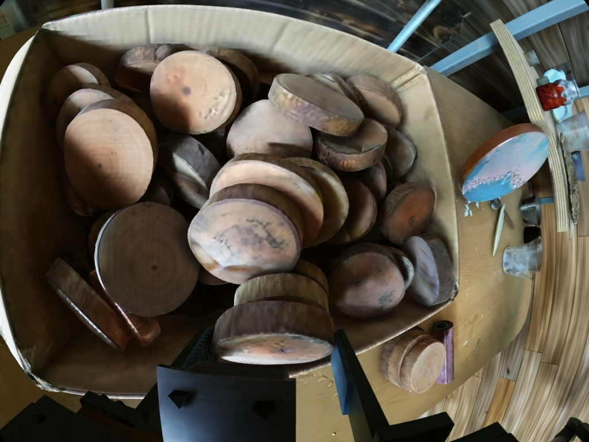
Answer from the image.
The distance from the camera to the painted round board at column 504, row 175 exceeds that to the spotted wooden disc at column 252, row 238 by 14.1 centimetres.
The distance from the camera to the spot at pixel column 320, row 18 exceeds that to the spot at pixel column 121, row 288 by 22.8 centimetres.
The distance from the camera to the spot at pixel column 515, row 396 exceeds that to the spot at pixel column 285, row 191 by 39.5 centimetres.
